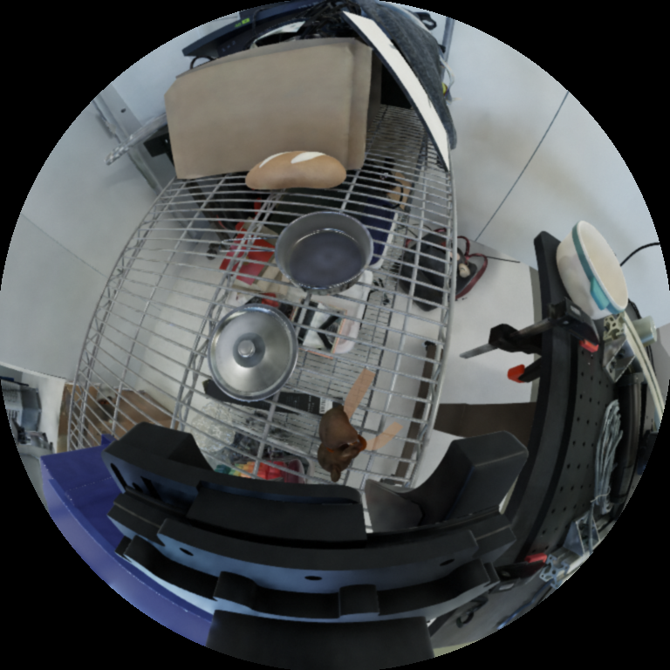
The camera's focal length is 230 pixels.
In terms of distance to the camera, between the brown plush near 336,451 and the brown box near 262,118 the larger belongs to the brown box.
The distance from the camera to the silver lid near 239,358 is 8.4 inches.
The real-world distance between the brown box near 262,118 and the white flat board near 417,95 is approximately 9.5 inches.
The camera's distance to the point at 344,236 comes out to 9.9 inches.
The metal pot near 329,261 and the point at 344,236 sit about 1.5 inches from each other.
